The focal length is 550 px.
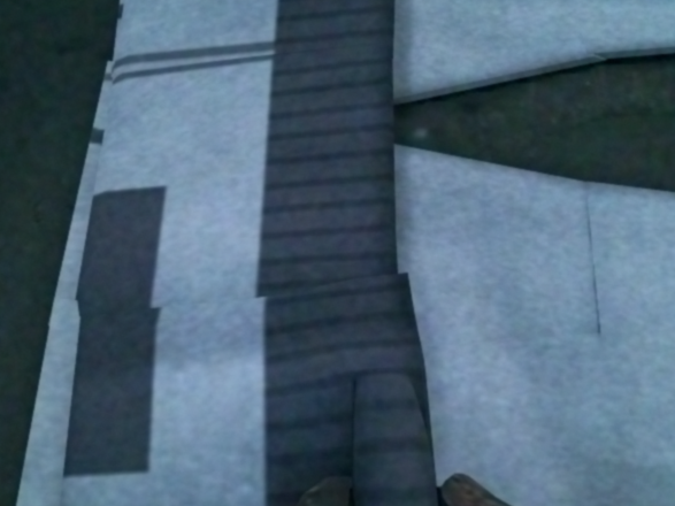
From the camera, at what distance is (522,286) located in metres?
0.16

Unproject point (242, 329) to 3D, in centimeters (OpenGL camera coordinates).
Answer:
(-2.2, -1.8, -12.4)

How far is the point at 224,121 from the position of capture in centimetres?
15.3

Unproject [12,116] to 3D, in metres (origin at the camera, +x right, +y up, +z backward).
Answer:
(-0.109, 0.044, -0.190)

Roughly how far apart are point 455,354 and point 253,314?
6.4 cm

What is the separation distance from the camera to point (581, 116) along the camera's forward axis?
199 millimetres

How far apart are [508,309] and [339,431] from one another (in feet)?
0.26

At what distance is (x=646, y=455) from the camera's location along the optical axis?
0.465ft

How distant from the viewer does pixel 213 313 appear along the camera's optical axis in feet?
0.42

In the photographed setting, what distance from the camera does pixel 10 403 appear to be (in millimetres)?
155

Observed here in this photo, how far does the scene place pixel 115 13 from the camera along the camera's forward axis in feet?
0.68

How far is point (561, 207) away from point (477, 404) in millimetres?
68

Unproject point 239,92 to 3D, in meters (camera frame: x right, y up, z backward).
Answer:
(-0.027, 0.043, -0.155)

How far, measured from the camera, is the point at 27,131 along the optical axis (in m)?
0.19

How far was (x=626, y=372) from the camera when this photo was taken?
0.494 ft

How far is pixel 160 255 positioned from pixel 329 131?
0.05 meters
